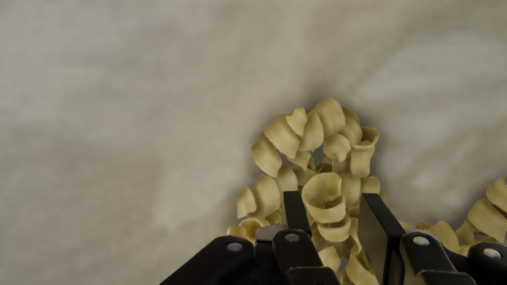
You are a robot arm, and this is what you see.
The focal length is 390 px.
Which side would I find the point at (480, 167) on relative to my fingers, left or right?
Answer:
right
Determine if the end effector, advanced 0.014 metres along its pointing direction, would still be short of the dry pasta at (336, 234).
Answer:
Yes.
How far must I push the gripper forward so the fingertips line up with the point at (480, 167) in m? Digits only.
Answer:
0.043
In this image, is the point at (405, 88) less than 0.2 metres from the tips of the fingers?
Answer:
Yes.
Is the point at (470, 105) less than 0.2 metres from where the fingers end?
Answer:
Yes.
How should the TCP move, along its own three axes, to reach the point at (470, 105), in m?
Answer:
0.080 to the right, 0.038 up, 0.046 forward
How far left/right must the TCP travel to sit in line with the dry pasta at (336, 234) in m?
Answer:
0.010 to the right
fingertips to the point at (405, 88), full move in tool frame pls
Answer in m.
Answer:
0.047 to the right, 0.046 up, 0.054 forward
